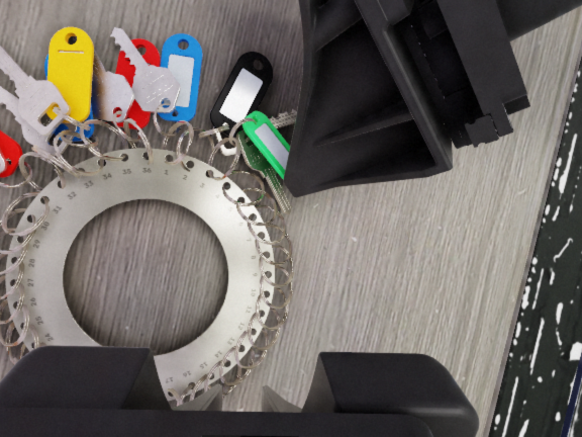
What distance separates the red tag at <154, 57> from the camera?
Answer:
0.166 m
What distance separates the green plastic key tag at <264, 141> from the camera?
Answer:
0.171 m
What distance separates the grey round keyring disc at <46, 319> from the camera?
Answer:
0.152 m
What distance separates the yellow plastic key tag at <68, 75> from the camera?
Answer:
0.150 m
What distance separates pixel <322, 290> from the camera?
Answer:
0.205 m
